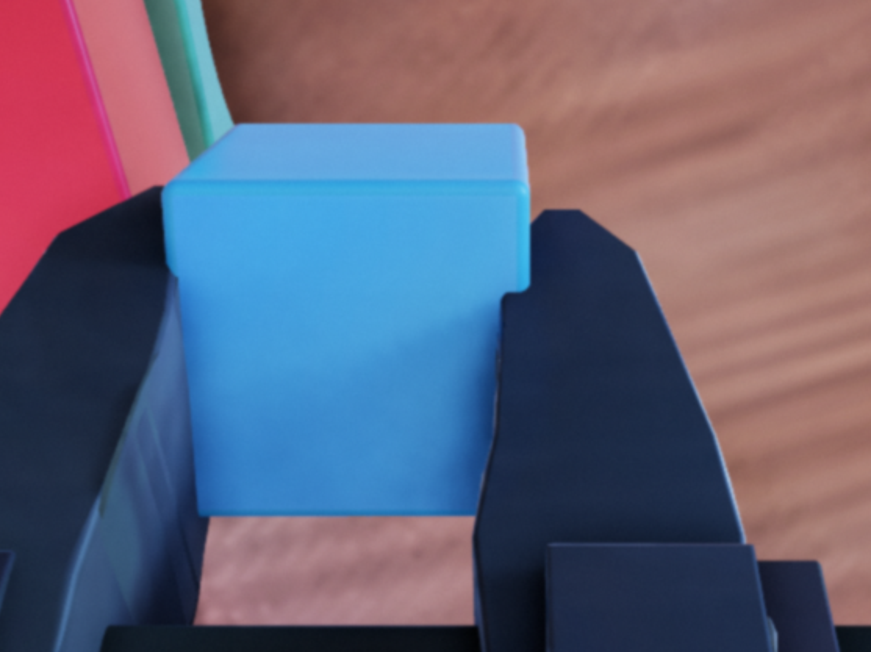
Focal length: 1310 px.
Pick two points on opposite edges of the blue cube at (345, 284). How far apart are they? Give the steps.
Physical size ≈ 3.7 cm
Edge pixels: (345, 123), (345, 515)
Apparent size = 515 − 123 = 392 px
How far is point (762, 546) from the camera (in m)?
0.22
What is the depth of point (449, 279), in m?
0.10
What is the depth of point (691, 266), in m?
0.21
